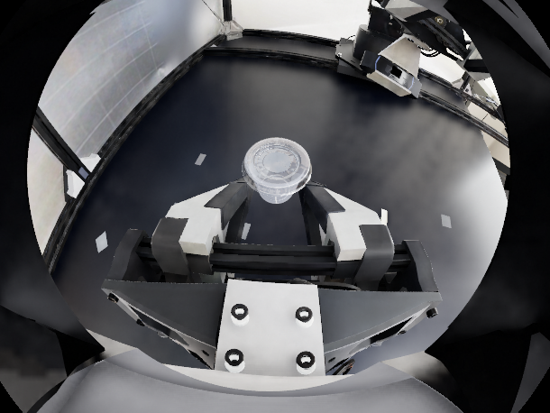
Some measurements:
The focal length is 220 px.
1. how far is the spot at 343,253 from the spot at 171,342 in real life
About 0.197 meters.
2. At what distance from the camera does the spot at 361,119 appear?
0.334 meters.
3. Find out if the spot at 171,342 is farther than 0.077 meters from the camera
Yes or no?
Yes.
